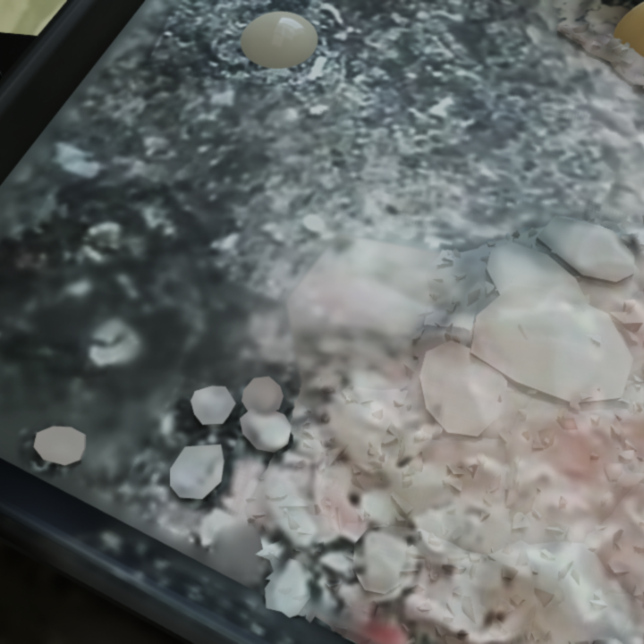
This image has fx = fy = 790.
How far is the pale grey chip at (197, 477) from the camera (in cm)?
23.8
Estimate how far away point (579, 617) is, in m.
0.202
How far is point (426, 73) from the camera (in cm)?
29.6
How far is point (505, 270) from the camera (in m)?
0.247
